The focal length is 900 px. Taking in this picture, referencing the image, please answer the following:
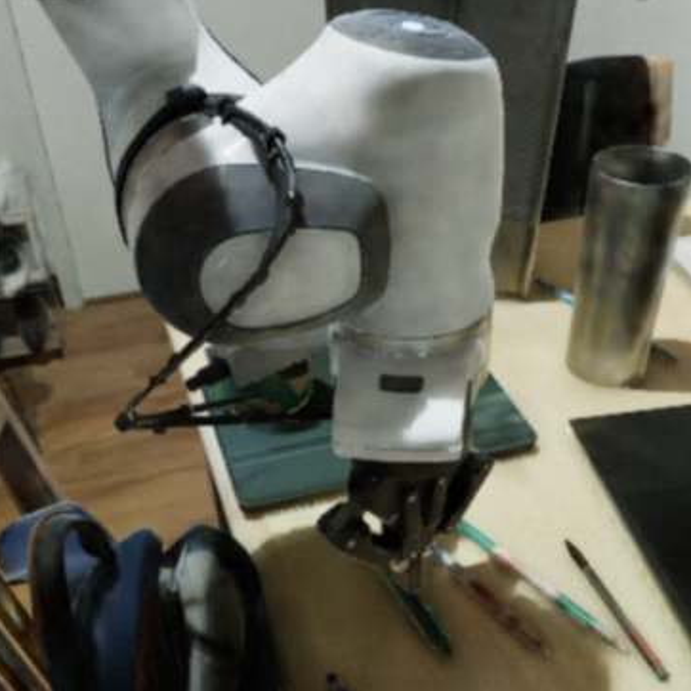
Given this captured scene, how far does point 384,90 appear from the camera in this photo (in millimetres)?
382

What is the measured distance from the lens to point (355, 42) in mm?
386

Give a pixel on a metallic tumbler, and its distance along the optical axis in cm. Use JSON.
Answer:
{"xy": [651, 197], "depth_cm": 70.7}

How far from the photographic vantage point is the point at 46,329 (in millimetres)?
2252

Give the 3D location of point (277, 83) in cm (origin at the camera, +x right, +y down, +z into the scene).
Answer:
(-2.9, -10.8, 40.1)

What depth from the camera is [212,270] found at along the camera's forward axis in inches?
15.06

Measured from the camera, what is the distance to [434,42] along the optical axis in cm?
38.7

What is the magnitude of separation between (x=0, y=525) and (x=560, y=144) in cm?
128.0

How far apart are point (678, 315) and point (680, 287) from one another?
5.9cm

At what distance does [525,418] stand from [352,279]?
41.7 centimetres

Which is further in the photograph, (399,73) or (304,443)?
(304,443)

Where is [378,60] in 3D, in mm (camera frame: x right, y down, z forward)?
(13, -112, 380)

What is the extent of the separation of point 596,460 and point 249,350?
0.329 meters

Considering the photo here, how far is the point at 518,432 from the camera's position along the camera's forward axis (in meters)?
0.741

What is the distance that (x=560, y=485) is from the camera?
27.68 inches

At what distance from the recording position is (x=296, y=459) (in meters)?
0.718
